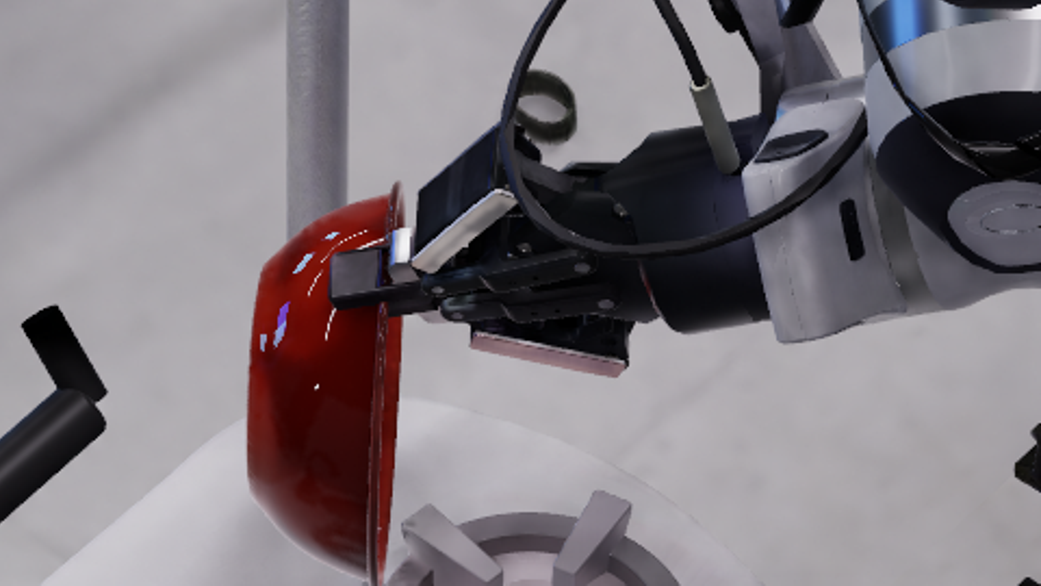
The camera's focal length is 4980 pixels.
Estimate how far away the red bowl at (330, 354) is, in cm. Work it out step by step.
Real size: about 13.2 cm
Edge pixels: (315, 559), (331, 211)
Size in pixels = sqrt((331 - 315)^2 + (559 - 211)^2) = 348 px
Distance from the camera = focal length * real size / size in pixels = 4980 * 13.2 / 348 = 188.9 cm
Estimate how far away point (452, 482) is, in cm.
208.9
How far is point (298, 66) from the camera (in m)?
1.941
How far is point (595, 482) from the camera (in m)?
2.091
